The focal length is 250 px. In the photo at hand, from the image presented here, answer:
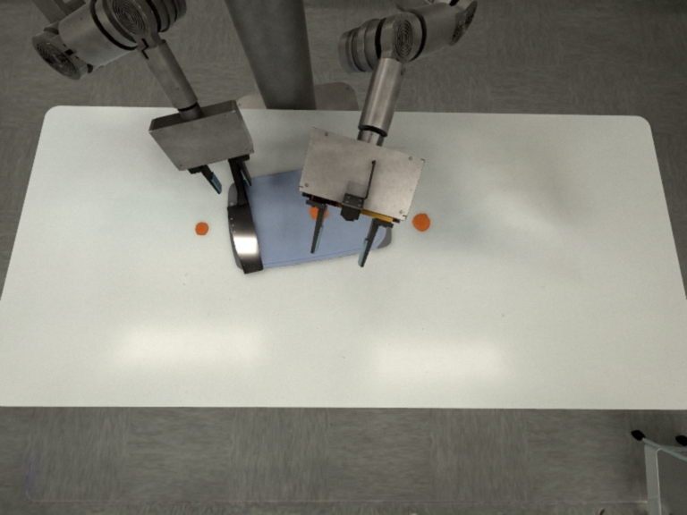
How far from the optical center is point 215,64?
1601 millimetres

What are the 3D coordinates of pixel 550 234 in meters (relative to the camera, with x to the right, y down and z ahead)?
(0.526, -0.058, 0.638)

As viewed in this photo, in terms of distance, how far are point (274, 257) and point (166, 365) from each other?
13.50 inches

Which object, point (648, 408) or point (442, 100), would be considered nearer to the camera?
point (648, 408)

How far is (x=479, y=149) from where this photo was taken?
2.211ft

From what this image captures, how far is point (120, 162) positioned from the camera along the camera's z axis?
0.655 m

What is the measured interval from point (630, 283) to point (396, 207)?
707 millimetres

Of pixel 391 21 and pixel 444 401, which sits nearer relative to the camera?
pixel 391 21

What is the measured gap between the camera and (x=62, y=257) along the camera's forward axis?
61.3 cm

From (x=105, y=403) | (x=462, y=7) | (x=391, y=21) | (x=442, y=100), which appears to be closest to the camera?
(x=391, y=21)

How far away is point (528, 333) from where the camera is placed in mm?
597

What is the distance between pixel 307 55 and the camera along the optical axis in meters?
0.610

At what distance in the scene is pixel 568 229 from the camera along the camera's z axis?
0.641 meters

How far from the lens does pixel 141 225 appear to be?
0.629 metres

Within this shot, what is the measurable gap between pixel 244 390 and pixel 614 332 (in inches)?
34.72

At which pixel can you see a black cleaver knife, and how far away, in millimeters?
[240,232], 618 millimeters

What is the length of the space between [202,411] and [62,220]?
3.557ft

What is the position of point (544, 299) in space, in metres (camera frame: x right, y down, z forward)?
(0.489, 0.101, 0.611)
